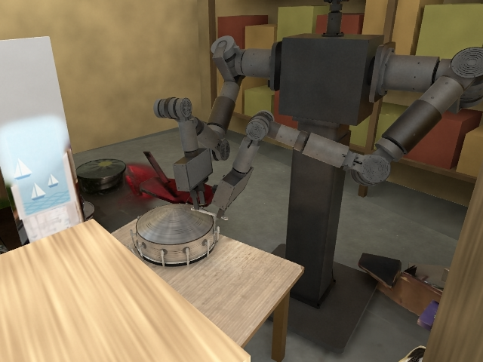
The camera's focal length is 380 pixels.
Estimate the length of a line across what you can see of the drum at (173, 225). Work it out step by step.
True span ~ 22.7 cm
Edge pixels: (172, 203), (177, 266)
Apparent span = sqrt((177 - 172)**2 + (266 - 203)**2) = 63 px
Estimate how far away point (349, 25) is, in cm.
221.6
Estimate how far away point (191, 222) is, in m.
1.267
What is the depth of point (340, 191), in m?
1.423
